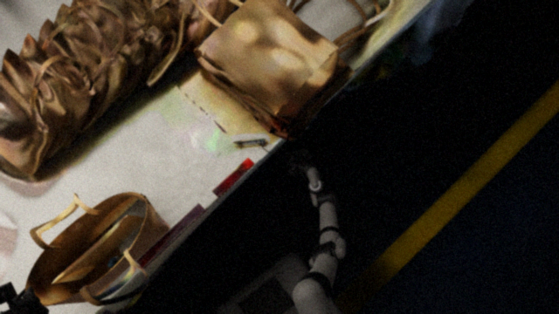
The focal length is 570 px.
Could you check if the tan bag near (73, 252) is closer to the camera than 1.2 metres? Yes or no?

no

Is the spot at pixel (40, 122) more in the foreground than the spot at pixel (545, 95)? Yes or no?

yes

Please tell me the depth of the spot at pixel (283, 43) as seen from the camera. In m, please. Reply in plain English.

The spot at pixel (283, 43) has a depth from the camera of 1.70 metres.

Report the depth value at the spot at pixel (49, 282). In m, please. Reply in plain English.

In this image, the depth of the spot at pixel (49, 282) is roughly 1.68 metres.

